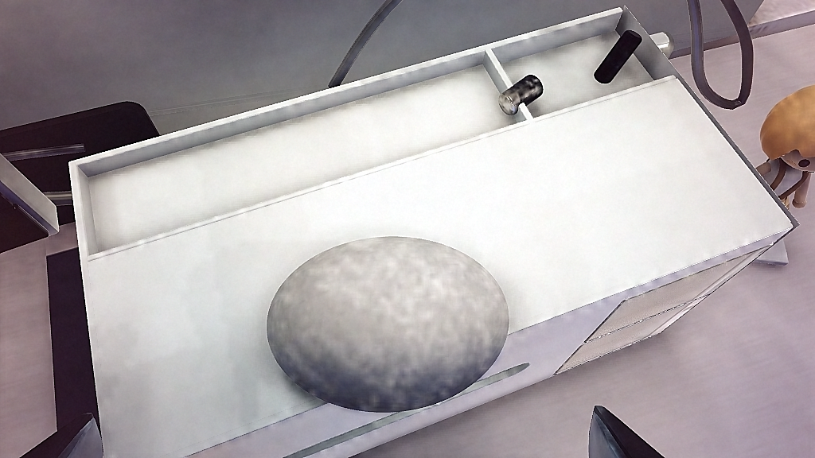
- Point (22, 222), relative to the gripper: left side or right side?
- left
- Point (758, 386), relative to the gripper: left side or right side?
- right
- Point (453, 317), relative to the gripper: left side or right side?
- right
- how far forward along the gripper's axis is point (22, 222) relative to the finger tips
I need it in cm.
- approx. 3.5 centimetres
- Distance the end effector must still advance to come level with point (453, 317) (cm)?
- approx. 4.0 centimetres
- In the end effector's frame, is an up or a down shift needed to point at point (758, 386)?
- down
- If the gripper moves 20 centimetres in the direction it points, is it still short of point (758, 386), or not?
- nope
